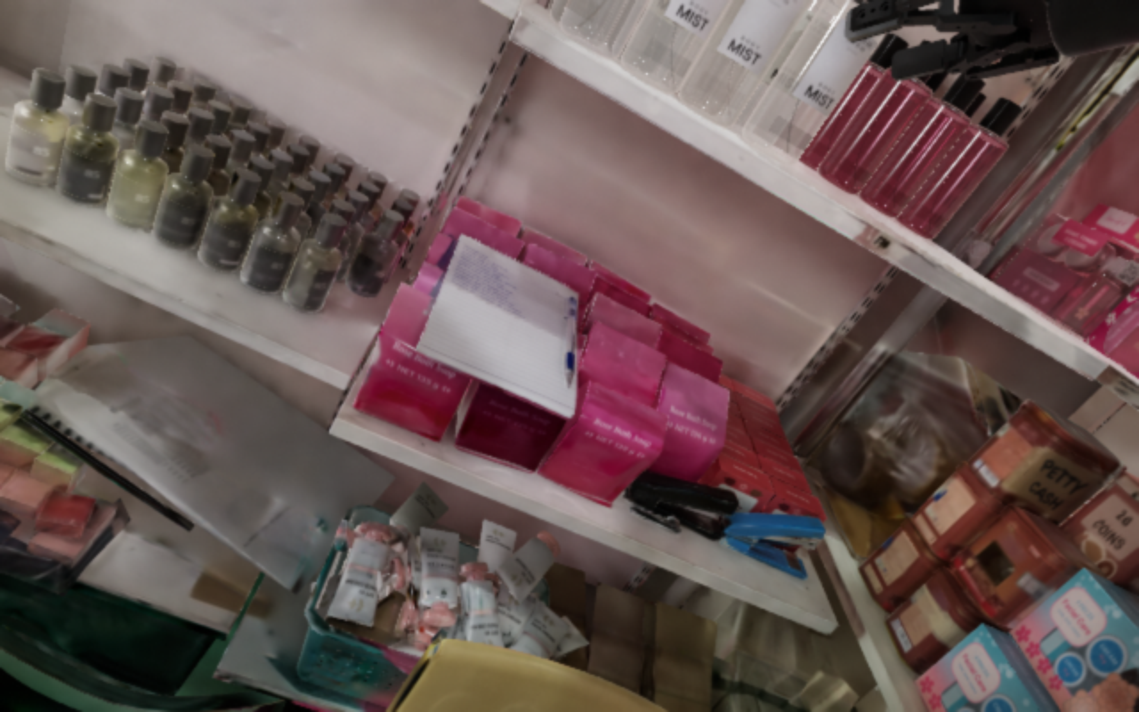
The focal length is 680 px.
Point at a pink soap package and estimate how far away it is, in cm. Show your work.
Location: (411, 387)
Endpoints: (375, 344), (469, 383)
Size in pixels = √((469 - 375)² + (383 - 344)²) = 102 px
Actual size ≈ 9.0 cm
Distance from the camera = focal length × actual size / size in pixels = 680 × 9.0 / 102 = 60.0 cm
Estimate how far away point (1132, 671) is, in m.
0.587
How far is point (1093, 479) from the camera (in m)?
0.731
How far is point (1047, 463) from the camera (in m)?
0.722
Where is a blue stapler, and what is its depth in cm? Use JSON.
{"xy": [744, 533], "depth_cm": 75.3}
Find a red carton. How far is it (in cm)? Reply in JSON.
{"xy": [755, 488], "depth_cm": 76.0}
